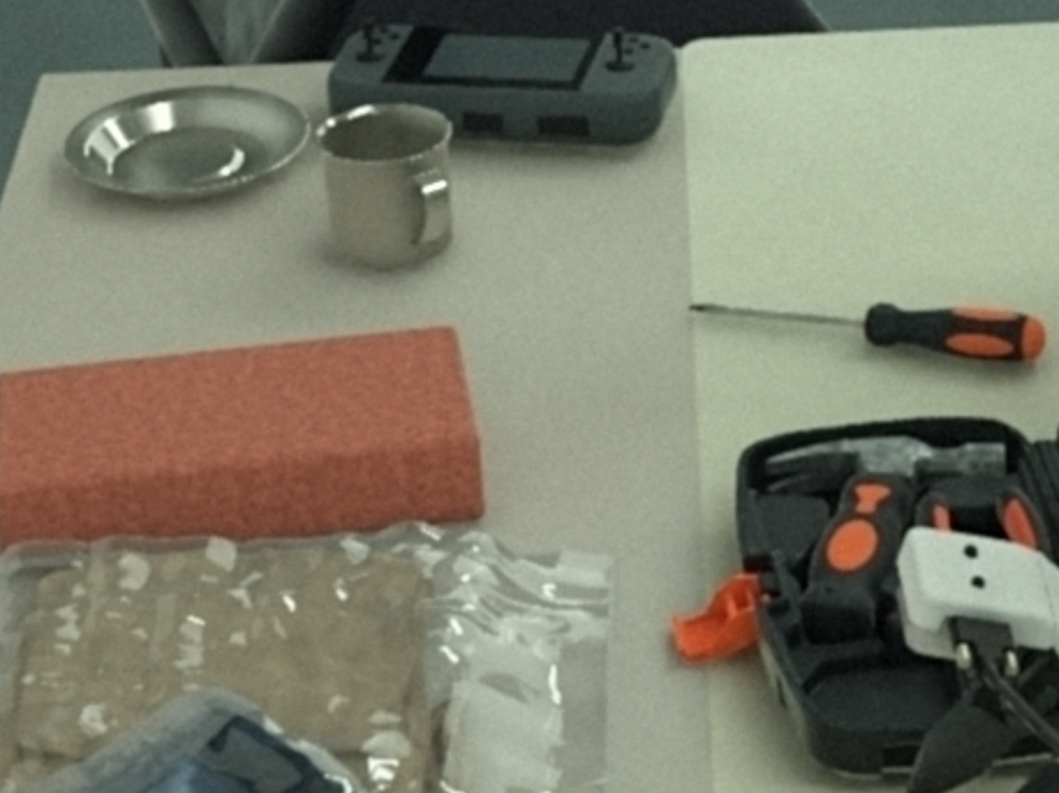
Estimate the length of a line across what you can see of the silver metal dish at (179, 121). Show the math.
Physical span ~ 13.6 cm
Edges: (64, 155), (309, 128)
Span in pixels = sqrt((309 - 64)**2 + (155 - 128)**2) = 246 px
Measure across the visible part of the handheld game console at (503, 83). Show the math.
Physical span ~ 19.4 cm
Edges: (326, 77), (674, 90)
Span in pixels = sqrt((674 - 326)**2 + (90 - 77)**2) = 348 px
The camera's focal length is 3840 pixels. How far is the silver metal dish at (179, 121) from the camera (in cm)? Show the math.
Depth = focal length * physical span / span in pixels = 3840 * 13.6 / 246 = 212.3 cm
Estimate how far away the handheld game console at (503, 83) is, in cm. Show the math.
Depth = focal length * physical span / span in pixels = 3840 * 19.4 / 348 = 214.1 cm
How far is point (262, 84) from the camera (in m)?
2.225
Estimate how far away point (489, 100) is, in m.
2.110
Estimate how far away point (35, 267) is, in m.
2.036
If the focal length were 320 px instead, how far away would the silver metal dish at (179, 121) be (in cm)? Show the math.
Depth = focal length * physical span / span in pixels = 320 * 13.6 / 246 = 17.7 cm
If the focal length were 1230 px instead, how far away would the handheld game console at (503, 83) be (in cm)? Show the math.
Depth = focal length * physical span / span in pixels = 1230 * 19.4 / 348 = 68.6 cm
